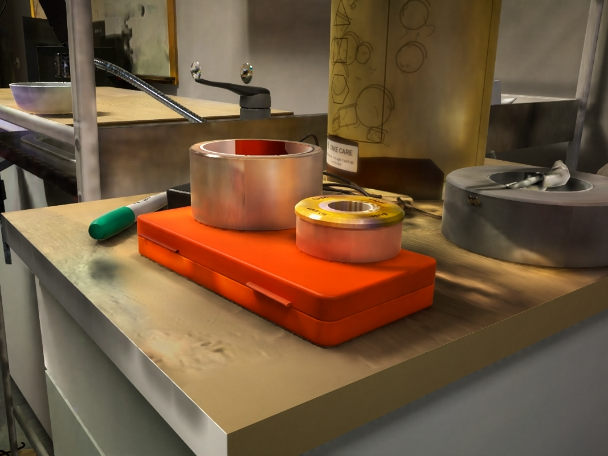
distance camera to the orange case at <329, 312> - 293 mm
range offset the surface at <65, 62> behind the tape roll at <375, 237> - 401 mm
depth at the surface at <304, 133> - 831 mm
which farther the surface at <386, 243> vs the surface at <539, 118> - The surface at <539, 118>
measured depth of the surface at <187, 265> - 380 mm
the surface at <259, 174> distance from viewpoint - 380 mm
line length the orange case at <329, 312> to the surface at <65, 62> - 595 mm
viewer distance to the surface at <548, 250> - 417 mm
